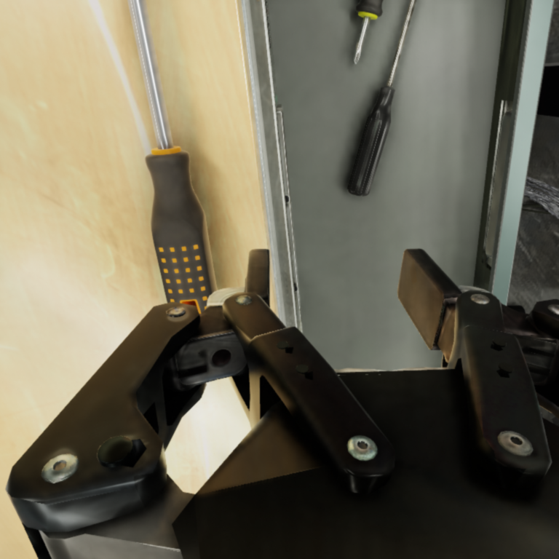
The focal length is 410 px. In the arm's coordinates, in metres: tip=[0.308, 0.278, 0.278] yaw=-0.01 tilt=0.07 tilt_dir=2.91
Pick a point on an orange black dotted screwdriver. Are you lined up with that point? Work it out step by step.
Orange black dotted screwdriver: at (185, 226)
Where the gripper would land: (306, 154)
Error right in the picture ≈ -0.072 m
Error up in the picture ≈ 0.000 m
Picture right, in the arm's axes = (cos(yaw), sin(yaw)) = (cos(-0.01), sin(-0.01)) = (1.000, -0.010)
Picture up, in the arm's axes = (-sin(yaw), cos(yaw)) = (0.010, 1.000)
Move = error right * picture right + error up * picture up = -0.072 * (1.000, -0.010) + 0.000 * (0.010, 1.000) = (-0.072, 0.001) m
Goal = tip + move = (0.308, 0.278) + (-0.072, 0.001) = (0.236, 0.279) m
Length of the move = sqrt((-0.072)^2 + 0.001^2) = 0.072 m
Lined up (within 0.02 m)? 0.072 >= 0.02, so no
